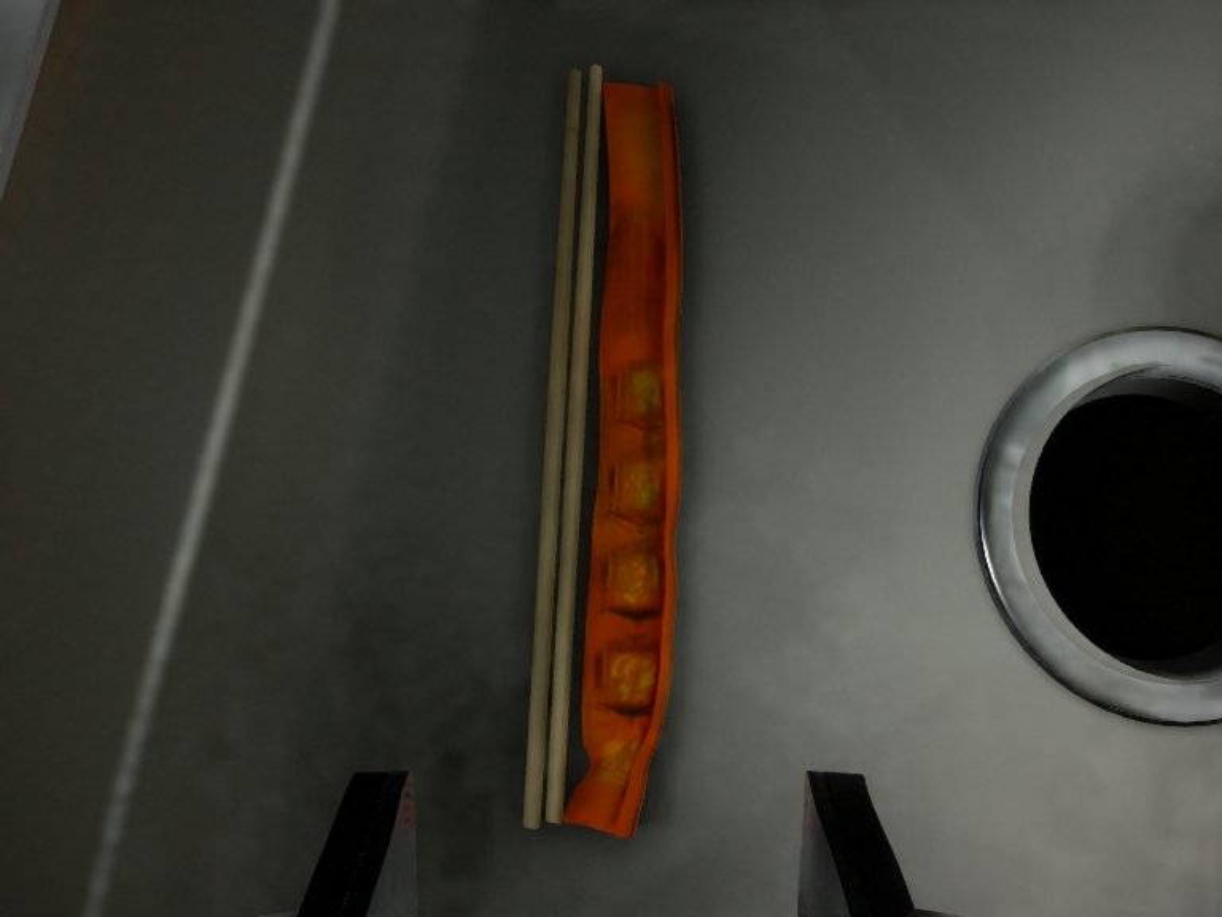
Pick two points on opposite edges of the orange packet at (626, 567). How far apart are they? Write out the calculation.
Real size ≈ 21.7 cm
Edge pixels: (612, 832), (654, 89)
Size in pixels = sqrt((654 - 612)^2 + (832 - 89)^2) = 744 px
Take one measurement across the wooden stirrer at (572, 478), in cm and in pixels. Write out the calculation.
Real size ≈ 22.2 cm
Edge pixels: (553, 822), (596, 65)
Size in pixels = sqrt((596 - 553)^2 + (822 - 65)^2) = 758 px
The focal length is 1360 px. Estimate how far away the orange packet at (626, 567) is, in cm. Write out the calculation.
Depth = focal length * real size / size in pixels = 1360 * 21.7 / 744 = 39.7 cm
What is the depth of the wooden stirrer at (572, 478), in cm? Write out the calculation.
Depth = focal length * real size / size in pixels = 1360 * 22.2 / 758 = 39.8 cm
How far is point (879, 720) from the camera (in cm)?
38.9
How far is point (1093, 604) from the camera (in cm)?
43.1
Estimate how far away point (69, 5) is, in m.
0.256
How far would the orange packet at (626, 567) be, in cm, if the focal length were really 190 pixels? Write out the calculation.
Depth = focal length * real size / size in pixels = 190 * 21.7 / 744 = 5.5 cm
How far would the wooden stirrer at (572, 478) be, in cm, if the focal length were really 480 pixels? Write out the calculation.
Depth = focal length * real size / size in pixels = 480 * 22.2 / 758 = 14.1 cm
